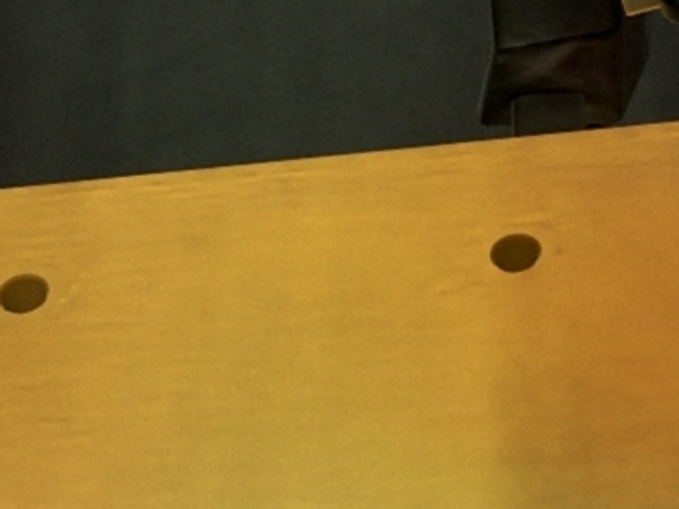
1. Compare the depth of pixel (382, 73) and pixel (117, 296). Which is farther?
Pixel (382, 73) is farther.
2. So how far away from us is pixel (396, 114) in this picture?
Depth: 219.5 centimetres.
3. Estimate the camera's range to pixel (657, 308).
About 96.0 centimetres from the camera.
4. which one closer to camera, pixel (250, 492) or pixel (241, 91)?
Pixel (250, 492) is nearer the lens.
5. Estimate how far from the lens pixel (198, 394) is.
96.3 centimetres, roughly.
